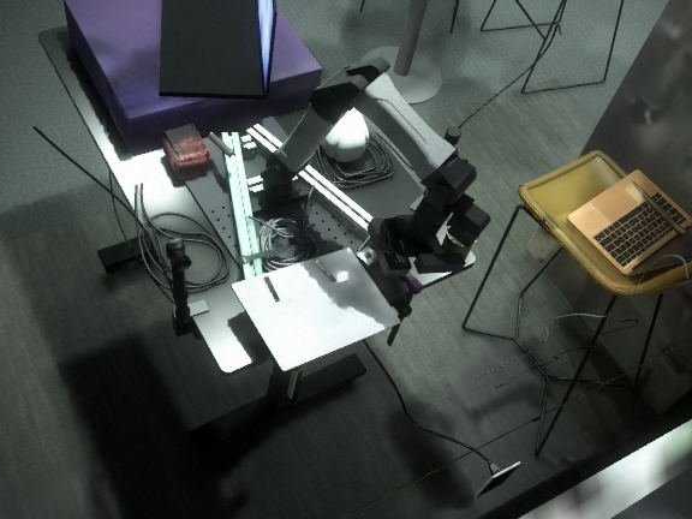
How far do you reckon the small white board located at column 321, row 323 is from the grey cable coil located at column 292, row 225?
Answer: Estimated: 0.25 metres.
What's the depth of the yellow chair located at column 594, row 173 in this frame?
Answer: It's about 2.02 metres away.
Which one's further back, the small white board located at column 321, row 323 or the gold laptop located at column 612, row 230?
Answer: My answer is the gold laptop.
Between the dark cable coil located at column 386, row 162 and pixel column 216, row 296, which is nearer the lens?
Answer: Pixel column 216, row 296.
